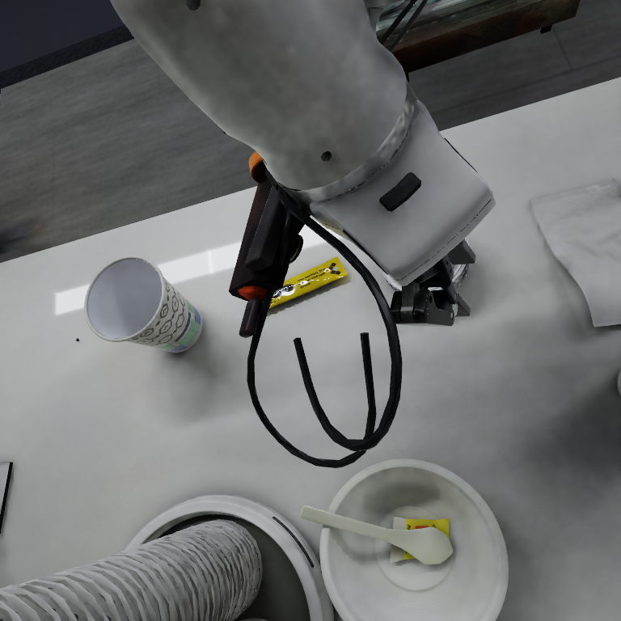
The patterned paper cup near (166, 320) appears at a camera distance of 19.9 inches.
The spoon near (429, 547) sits 17.6 inches from the camera.
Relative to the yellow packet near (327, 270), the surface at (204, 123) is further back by 49.3 inches.
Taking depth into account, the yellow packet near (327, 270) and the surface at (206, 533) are 11.6 inches apart.
